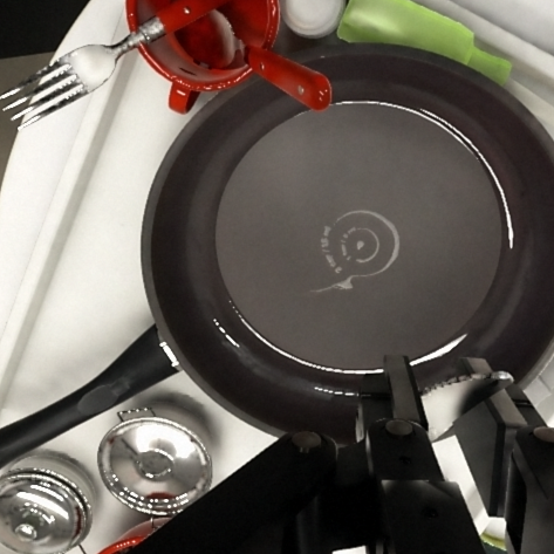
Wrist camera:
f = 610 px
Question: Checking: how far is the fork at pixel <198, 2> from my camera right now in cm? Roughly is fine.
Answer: 38 cm

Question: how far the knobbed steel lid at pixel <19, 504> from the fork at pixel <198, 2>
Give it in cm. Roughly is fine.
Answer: 46 cm

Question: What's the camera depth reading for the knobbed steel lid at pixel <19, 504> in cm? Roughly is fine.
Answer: 57 cm

